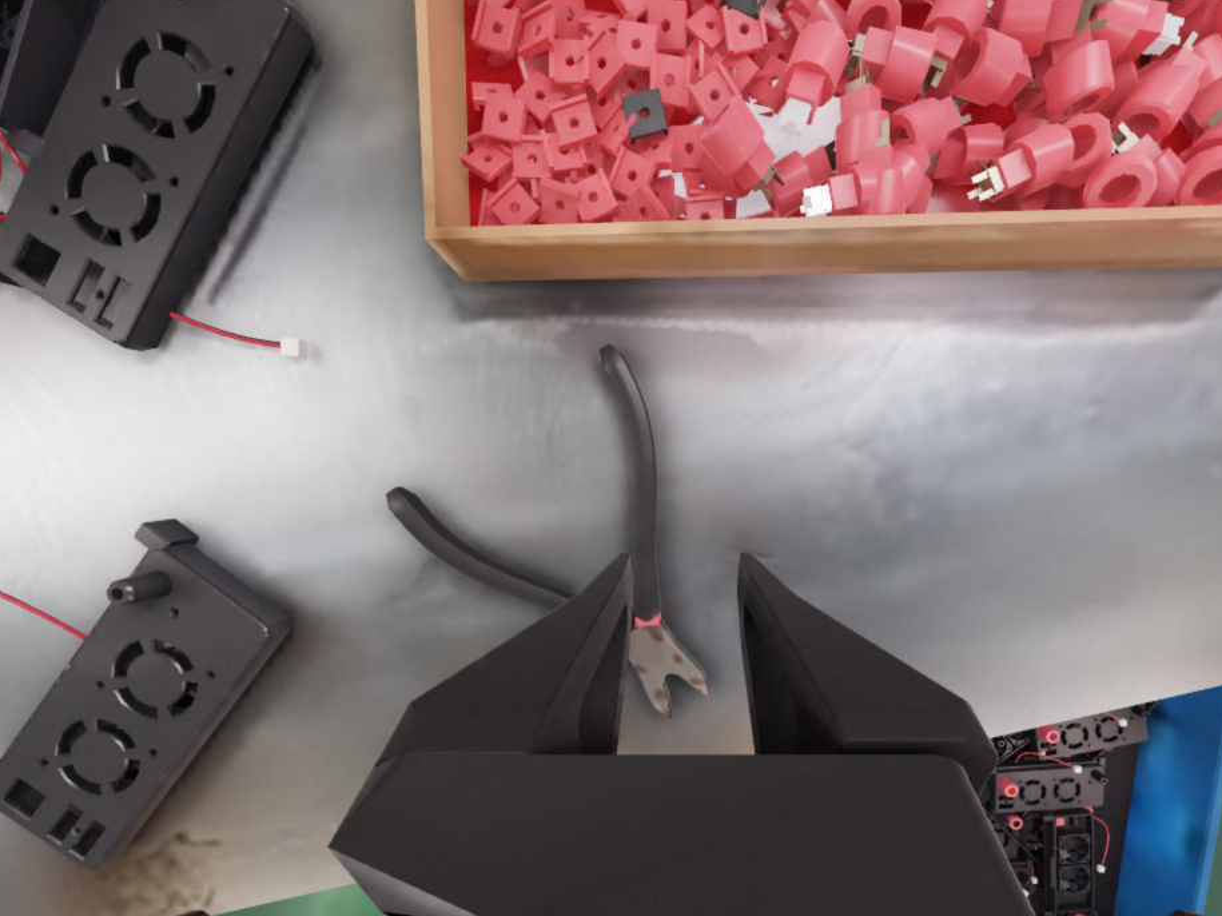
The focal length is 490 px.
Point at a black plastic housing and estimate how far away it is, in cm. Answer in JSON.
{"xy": [118, 701], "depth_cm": 19.7}
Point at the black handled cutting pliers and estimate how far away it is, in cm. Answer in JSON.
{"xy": [647, 660], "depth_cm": 20.0}
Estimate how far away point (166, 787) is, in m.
0.207
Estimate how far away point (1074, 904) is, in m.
0.644
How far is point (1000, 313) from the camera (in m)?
0.193
